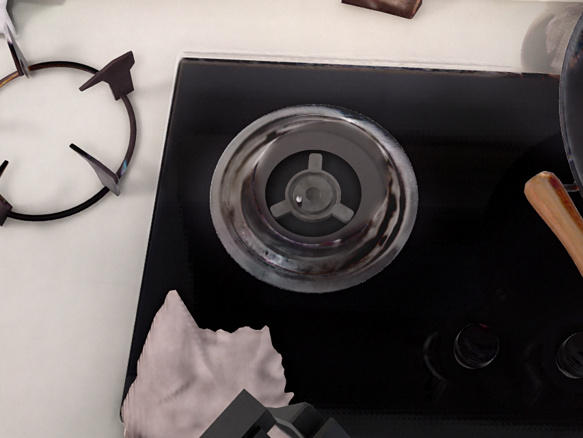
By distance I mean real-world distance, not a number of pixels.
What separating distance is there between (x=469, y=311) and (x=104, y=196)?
1.291 feet

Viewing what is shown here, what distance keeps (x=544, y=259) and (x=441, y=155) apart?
148 mm

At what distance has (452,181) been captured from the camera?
79.4 cm

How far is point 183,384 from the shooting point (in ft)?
2.279

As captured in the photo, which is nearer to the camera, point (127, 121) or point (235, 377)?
point (235, 377)

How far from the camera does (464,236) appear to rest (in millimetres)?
769

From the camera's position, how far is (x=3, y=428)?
0.713m

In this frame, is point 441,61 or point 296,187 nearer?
point 296,187

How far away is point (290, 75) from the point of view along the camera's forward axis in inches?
33.52

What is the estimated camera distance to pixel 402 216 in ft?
2.537

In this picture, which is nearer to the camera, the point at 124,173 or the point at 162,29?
the point at 124,173

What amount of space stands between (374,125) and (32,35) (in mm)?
419

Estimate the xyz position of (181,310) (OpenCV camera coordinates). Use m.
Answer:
(-0.106, 0.088, 0.731)

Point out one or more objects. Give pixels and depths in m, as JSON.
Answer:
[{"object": "steel drip tray", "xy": [233, 206], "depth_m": 0.789}]

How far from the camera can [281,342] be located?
732 mm

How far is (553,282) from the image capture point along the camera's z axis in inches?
29.44

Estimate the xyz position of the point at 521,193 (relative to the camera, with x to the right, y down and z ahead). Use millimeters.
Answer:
(236, -26, 786)

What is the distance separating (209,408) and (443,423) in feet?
0.701
